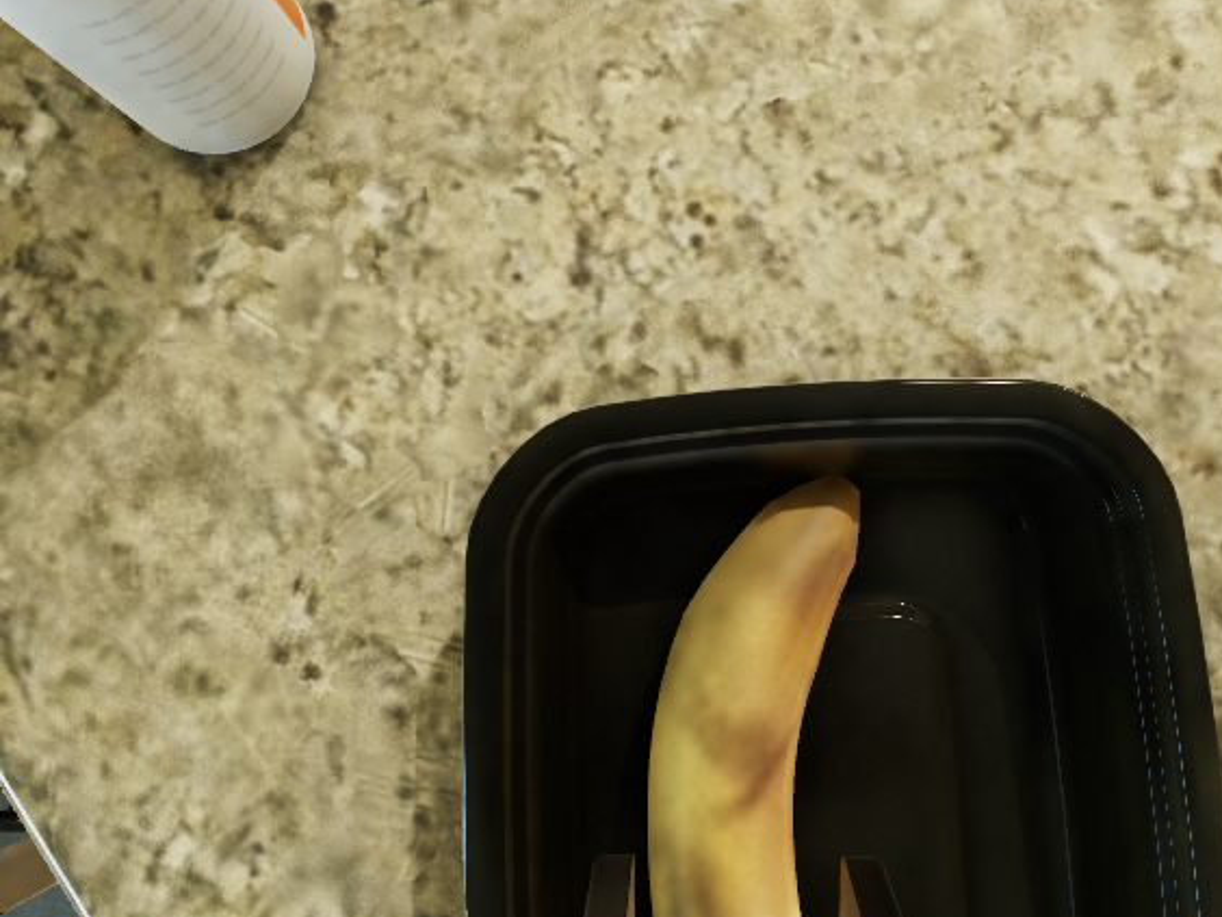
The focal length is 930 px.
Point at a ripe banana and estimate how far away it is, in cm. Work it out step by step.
Location: (748, 913)
Endpoints: (654, 718), (799, 733)
Span in pixels = sqrt((799 - 654)^2 + (733 - 718)^2) = 146 px
True span: about 3.2 cm
Distance = focal length * true span / span in pixels = 930 * 3.2 / 146 = 20.4 cm
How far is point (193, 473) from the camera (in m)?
0.233
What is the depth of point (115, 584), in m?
0.230
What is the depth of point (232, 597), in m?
0.230
